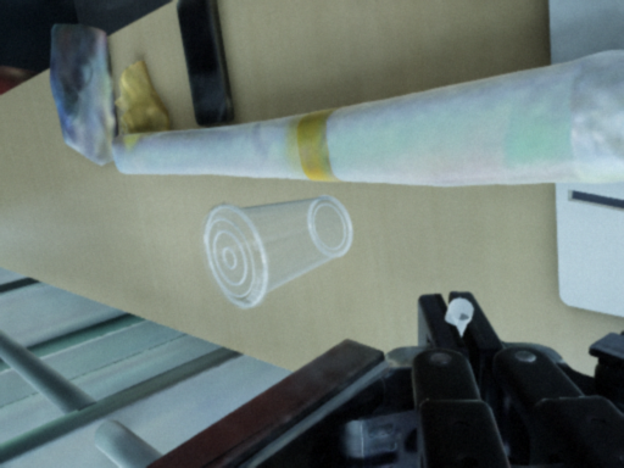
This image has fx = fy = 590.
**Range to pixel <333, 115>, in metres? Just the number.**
0.456

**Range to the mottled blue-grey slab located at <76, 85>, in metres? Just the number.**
0.961

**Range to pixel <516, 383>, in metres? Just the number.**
0.112

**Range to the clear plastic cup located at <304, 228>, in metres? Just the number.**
0.522

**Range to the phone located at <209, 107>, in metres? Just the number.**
0.690

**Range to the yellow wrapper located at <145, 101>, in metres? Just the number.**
0.787

